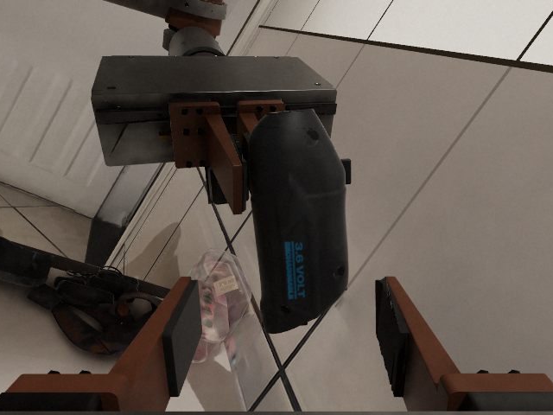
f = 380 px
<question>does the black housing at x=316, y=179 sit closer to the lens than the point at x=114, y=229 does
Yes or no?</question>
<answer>Yes.</answer>
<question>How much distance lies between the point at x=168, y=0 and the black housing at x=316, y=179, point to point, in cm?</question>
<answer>30.1 centimeters.</answer>
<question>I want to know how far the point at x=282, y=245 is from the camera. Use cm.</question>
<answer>17.4 centimeters.</answer>
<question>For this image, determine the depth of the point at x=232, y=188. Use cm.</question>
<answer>17.7 centimeters.</answer>
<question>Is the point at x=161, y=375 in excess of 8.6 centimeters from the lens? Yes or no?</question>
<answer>Yes.</answer>
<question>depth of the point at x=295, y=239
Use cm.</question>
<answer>17.3 centimeters.</answer>
